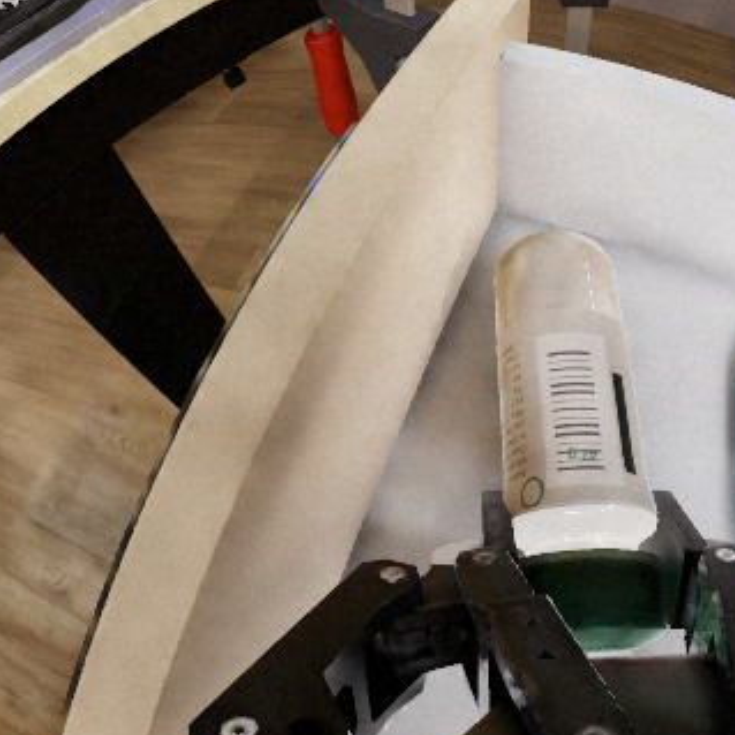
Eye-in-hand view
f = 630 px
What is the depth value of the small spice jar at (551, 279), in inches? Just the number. 6.5
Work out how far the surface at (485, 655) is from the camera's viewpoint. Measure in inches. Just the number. 3.7
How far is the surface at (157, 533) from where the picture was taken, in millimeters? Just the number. 107
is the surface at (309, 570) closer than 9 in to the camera Yes
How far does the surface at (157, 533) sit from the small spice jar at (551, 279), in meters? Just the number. 0.117
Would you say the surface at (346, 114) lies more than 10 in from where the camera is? Yes
